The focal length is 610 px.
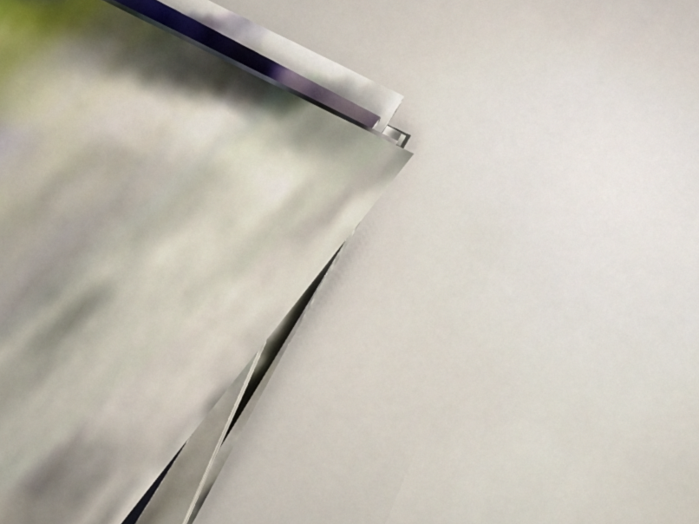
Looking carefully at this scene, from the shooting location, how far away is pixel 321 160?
174 mm

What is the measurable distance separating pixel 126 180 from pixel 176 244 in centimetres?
2.3

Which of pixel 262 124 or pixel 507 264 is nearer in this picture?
pixel 262 124

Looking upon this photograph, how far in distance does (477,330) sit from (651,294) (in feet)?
0.315

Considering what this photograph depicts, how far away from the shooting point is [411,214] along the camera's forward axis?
0.323 meters

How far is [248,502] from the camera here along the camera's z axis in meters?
0.337

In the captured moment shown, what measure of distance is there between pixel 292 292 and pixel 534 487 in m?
0.228

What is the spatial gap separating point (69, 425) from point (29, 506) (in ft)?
0.088

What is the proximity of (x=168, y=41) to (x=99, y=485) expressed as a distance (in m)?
0.131

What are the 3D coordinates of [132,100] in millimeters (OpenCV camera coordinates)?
(-62, -46, 173)

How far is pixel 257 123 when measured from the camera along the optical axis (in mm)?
173

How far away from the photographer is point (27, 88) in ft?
0.567

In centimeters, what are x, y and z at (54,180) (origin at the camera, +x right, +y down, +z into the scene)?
(-8.5, -2.3, 17.5)

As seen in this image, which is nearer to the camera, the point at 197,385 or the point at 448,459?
the point at 197,385

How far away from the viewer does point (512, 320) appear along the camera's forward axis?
0.328m

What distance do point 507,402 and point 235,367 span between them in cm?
19.9

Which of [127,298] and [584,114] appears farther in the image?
[584,114]

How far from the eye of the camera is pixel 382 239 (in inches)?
12.76

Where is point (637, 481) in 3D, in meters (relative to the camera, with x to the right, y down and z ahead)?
(0.158, 0.120, 0.335)

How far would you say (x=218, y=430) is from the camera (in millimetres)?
242

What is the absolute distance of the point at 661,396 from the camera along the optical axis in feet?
1.086
